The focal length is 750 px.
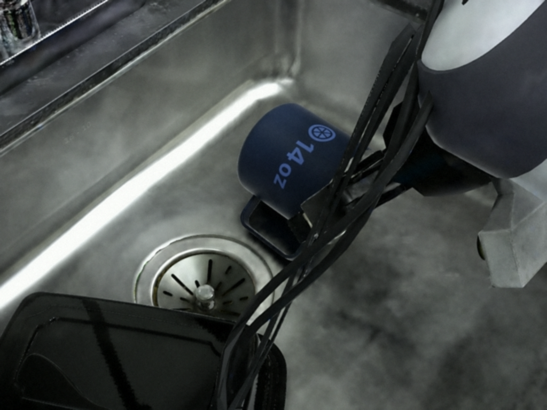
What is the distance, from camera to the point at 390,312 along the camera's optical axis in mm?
612

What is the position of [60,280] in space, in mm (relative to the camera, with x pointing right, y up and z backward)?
(-178, -63, -626)

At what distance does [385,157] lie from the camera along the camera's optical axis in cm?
34.3

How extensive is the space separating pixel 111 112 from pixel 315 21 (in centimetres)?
22.9

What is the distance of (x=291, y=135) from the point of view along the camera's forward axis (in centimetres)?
62.0

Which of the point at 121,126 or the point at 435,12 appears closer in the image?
the point at 435,12

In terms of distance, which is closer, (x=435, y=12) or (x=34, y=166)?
(x=435, y=12)

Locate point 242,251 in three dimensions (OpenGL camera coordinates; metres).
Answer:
(-0.028, -0.041, -0.661)

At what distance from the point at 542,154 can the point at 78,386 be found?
1.143 ft

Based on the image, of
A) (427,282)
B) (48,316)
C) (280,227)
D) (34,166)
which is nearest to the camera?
(48,316)

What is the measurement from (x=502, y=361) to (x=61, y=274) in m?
0.366

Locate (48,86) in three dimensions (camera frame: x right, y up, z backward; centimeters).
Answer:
(-17.1, 9.0, -57.0)

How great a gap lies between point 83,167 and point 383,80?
26.4 cm

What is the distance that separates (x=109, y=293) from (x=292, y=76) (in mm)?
303

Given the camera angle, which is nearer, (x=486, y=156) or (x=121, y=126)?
(x=486, y=156)

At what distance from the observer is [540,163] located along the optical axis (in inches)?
12.27

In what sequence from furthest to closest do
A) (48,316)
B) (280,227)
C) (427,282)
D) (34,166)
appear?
1. (280,227)
2. (427,282)
3. (34,166)
4. (48,316)

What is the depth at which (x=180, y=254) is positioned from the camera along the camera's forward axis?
2.164 ft

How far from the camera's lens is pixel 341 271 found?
640mm

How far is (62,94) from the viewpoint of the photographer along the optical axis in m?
0.565

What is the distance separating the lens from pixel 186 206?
2.243 feet

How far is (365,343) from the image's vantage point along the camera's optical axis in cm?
59.4

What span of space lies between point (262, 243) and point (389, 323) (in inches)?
5.25
